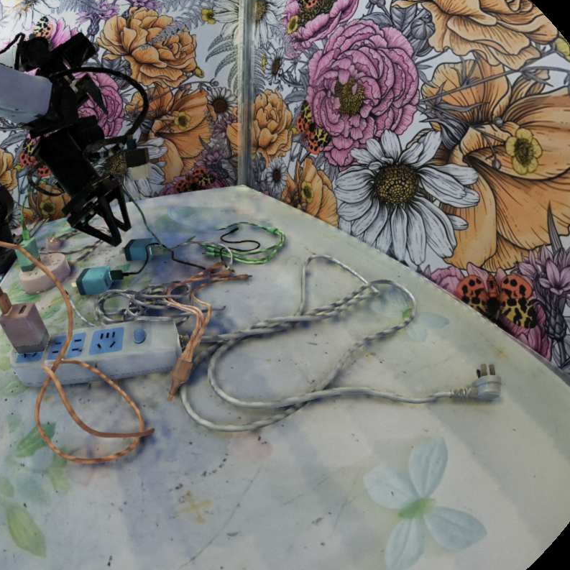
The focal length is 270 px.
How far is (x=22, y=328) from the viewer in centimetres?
15.8

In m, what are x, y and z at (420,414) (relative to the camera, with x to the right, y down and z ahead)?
(0.123, 0.114, 0.201)

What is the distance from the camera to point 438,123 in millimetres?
341

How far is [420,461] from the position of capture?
16.3cm

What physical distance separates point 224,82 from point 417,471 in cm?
106.4

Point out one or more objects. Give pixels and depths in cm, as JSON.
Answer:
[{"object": "pink plug", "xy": [24, 315], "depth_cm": 15.6}, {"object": "power strip cord", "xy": [200, 421], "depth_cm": 18.3}, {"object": "teal plug", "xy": [85, 281], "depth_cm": 29.5}, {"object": "orange charging cable", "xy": [41, 266], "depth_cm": 13.4}, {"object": "gray charging cable", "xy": [137, 302], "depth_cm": 26.0}]

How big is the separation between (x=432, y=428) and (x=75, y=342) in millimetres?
335

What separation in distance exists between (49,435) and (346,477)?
0.791ft

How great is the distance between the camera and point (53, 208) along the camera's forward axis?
0.624m

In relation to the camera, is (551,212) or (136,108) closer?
(551,212)

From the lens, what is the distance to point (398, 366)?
251mm

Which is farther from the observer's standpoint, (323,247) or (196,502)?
(323,247)

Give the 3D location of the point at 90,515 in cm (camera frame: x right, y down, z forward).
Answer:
(-12.6, 15.9, 9.9)

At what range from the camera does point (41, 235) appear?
500mm

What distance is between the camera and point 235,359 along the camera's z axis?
0.247 m

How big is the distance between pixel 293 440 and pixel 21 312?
0.264 meters

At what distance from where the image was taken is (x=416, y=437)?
0.182 m
